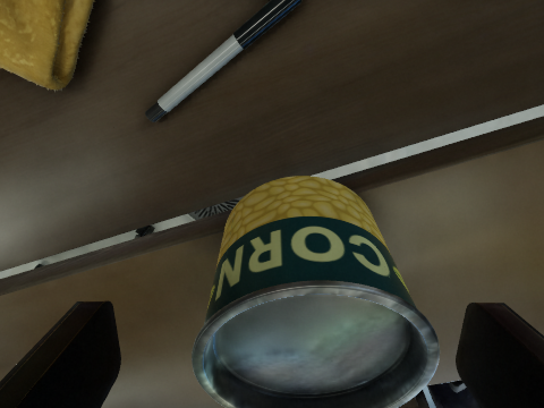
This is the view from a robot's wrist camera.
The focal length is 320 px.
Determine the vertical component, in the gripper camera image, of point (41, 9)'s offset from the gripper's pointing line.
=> Target offset 0.106 m up.
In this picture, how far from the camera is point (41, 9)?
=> 0.179 m.
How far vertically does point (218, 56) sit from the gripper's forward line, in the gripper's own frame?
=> Around 0.085 m up, I think.
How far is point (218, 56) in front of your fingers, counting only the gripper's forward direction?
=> Close to 0.145 m.
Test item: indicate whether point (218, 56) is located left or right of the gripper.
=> Confirmed: left.
